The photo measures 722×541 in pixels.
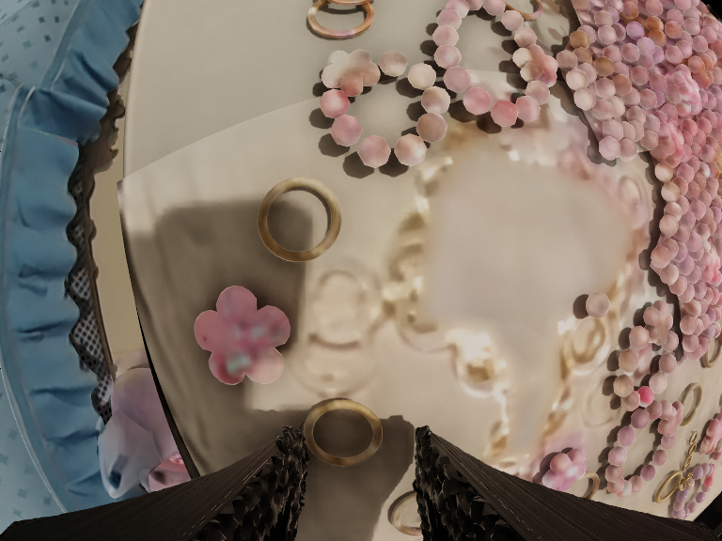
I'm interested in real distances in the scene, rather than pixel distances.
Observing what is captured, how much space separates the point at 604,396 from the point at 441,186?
97 mm

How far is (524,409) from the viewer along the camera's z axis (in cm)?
8.8

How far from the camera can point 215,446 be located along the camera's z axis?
0.285 ft

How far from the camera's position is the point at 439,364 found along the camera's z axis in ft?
0.285

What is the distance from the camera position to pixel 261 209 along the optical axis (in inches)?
3.21

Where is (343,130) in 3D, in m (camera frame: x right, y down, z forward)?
(-0.004, -0.035, 0.075)

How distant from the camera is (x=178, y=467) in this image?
53.9 cm

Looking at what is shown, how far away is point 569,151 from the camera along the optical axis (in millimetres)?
86

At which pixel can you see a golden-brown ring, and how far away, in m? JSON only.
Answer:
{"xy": [335, 461], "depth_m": 0.083}

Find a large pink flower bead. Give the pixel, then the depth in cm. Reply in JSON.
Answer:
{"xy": [243, 352], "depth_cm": 7.8}

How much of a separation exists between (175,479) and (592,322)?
0.847 m

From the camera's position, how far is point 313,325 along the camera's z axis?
0.086m

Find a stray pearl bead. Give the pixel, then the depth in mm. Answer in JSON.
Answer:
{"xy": [592, 306], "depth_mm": 80}

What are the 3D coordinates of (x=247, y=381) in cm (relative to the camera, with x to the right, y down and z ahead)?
(-3.3, 3.3, 8.6)

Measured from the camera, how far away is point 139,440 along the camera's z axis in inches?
15.97

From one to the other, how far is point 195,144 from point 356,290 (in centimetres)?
6.8

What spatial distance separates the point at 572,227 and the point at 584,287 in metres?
0.020
